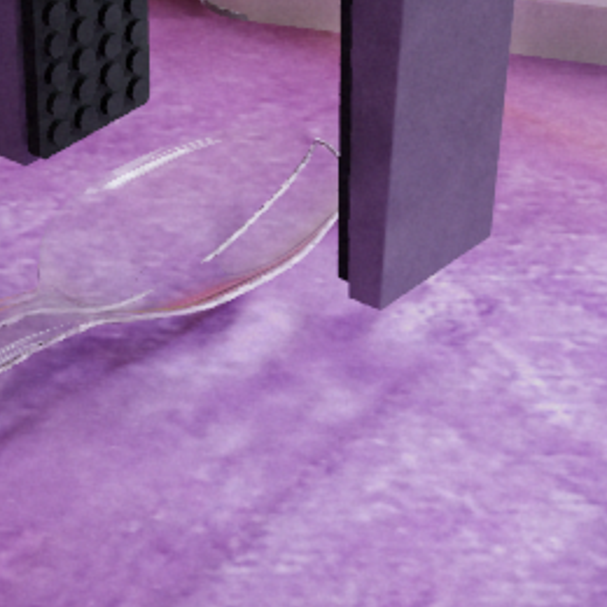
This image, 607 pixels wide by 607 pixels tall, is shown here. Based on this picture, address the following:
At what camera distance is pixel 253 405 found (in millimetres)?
377

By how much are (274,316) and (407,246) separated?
0.05m

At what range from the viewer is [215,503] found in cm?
35.8

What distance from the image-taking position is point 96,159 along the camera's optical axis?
1.409 feet

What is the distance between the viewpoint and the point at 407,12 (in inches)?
13.09

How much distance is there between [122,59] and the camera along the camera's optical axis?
386 millimetres

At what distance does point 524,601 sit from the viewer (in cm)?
34.6

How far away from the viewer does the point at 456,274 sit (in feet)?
1.34

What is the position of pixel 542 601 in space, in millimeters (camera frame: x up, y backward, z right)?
(-33, -346, 26)

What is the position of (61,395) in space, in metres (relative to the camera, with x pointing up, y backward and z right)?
(-0.011, -0.375, -0.029)

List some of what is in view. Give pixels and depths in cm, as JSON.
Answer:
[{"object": "clear plastic spoon", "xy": [115, 232], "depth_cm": 40.5}]

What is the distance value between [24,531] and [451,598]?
0.05m

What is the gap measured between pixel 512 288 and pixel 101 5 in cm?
6.8

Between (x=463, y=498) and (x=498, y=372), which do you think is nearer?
(x=463, y=498)

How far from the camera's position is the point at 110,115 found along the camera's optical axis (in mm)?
386

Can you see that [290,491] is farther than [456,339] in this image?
No
